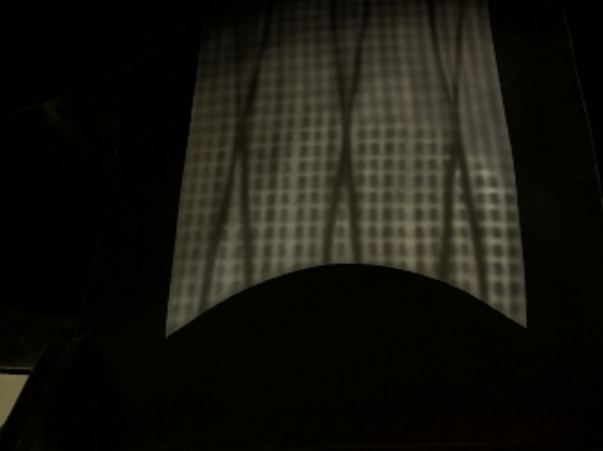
Q: Which is farther away in this picture, pixel 520,204 or pixel 15,428?
A: Pixel 520,204 is more distant.
Q: Compute the depth of pixel 483,228 in camera coordinates.
A: Somewhere near 14.7cm.
Q: How far is pixel 15,428 located from pixel 73,446?
A: About 1.6cm.
Q: From this vantage point, how far off is pixel 279,400?
A: Somewhere near 13.6cm.
Q: In this picture, how far from the camera is pixel 139,35?
A: Roughly 14.8cm from the viewpoint.
